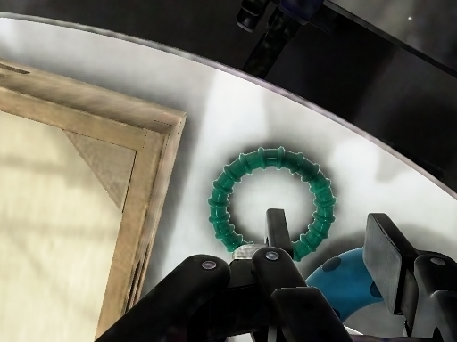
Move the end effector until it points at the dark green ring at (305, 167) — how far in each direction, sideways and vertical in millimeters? left 3 mm; up 14 mm
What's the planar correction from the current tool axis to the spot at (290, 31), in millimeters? right 3 mm; up 76 mm
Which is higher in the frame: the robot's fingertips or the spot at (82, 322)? the robot's fingertips
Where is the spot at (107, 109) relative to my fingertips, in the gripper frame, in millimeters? left 85 mm; up 46 mm; forward 5 mm
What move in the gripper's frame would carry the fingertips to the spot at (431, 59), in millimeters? right 95 mm; up 58 mm; forward 147 mm
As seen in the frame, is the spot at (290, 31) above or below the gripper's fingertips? above
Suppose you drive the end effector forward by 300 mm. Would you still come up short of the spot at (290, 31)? no
